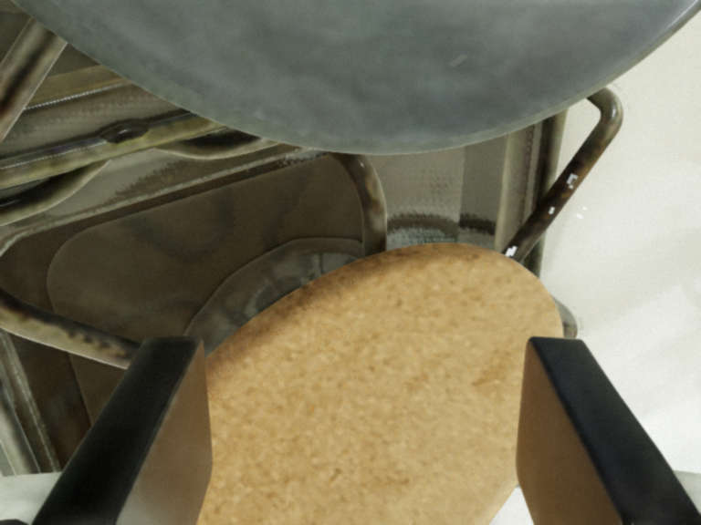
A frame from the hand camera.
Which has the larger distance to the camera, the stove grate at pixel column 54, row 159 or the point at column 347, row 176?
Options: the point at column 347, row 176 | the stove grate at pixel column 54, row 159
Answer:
the point at column 347, row 176
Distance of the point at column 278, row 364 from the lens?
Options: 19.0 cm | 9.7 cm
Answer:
19.0 cm
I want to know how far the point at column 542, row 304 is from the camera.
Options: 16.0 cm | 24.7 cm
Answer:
24.7 cm
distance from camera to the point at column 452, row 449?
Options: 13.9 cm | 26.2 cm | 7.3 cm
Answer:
26.2 cm
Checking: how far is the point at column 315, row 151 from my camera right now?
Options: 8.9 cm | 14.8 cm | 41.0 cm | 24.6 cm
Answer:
24.6 cm
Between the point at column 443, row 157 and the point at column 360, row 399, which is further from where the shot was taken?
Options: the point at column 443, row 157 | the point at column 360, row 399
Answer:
the point at column 443, row 157
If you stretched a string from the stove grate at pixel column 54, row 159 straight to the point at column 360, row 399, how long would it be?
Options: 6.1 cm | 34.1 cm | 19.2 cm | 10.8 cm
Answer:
10.8 cm
